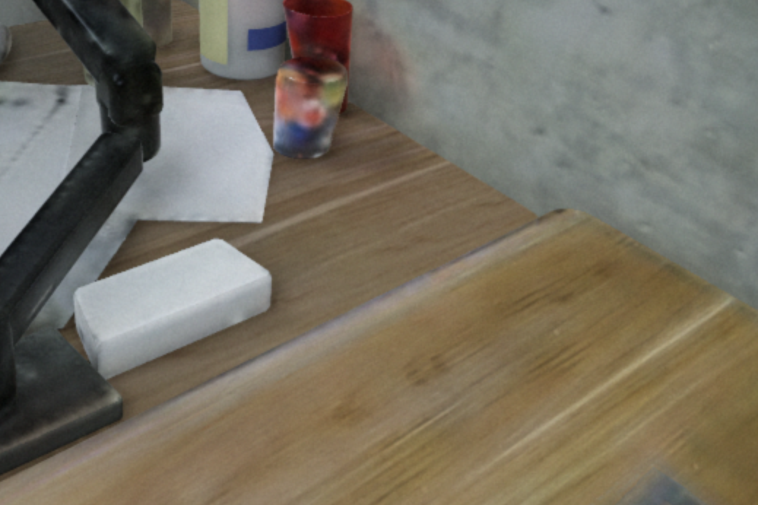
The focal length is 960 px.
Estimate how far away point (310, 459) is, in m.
0.602
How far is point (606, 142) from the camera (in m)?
0.887
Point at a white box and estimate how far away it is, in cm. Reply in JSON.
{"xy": [208, 301], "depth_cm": 73.3}
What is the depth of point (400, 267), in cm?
85.8
